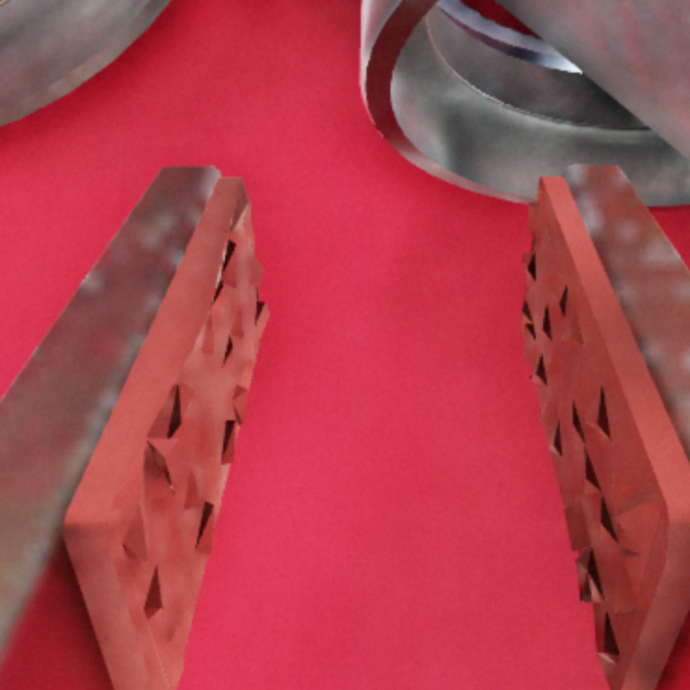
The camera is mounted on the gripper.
What's the depth to the point at (x=542, y=28)? Tell me briefly.
Answer:
Somewhere near 10.1 centimeters.
Assess if the point at (x=318, y=413) is at a larger distance from the camera than the point at (x=636, y=199). Write 1 for yes and 0 for no.
Answer:
1
Measure how far the point at (x=424, y=225) and the point at (x=365, y=203) are from each other. Tell me briefly.
Answer:
About 0.9 centimeters, straight-line.
Estimate, in the real 3D scene, the distance from the point at (x=352, y=538) to the point at (x=304, y=119). Tell me briefly.
Answer:
Around 5.7 centimeters.
Using depth, how far is the point at (x=542, y=28) from the point at (x=636, y=199)? Tell me briefly.
Answer:
5.2 centimeters or so.
What depth does the camera see the point at (x=304, y=119) at? Tell me briefly.
Answer:
Roughly 10.4 centimeters.
How much distance separates the camera from the point at (x=352, y=538)? Answer in a sentence.
Answer:
The depth is 9.9 centimeters.
Depth to the point at (x=365, y=203), please. Tell me briefly.
Answer:
Close to 10.4 centimeters.
